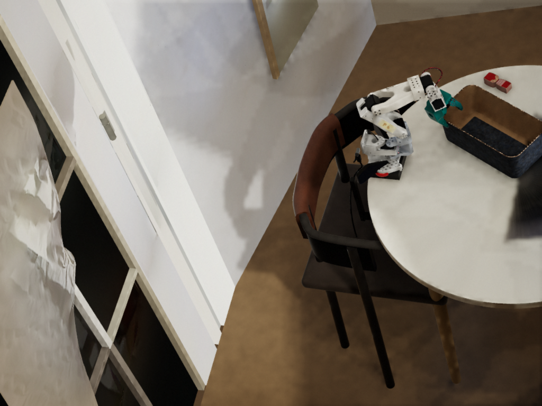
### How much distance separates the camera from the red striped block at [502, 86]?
3.2 m

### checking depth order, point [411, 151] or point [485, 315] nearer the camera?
point [411, 151]

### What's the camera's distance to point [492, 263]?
2.9 m

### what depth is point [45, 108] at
2.7 m

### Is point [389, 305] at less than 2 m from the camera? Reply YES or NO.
NO

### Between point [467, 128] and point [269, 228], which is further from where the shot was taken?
point [269, 228]

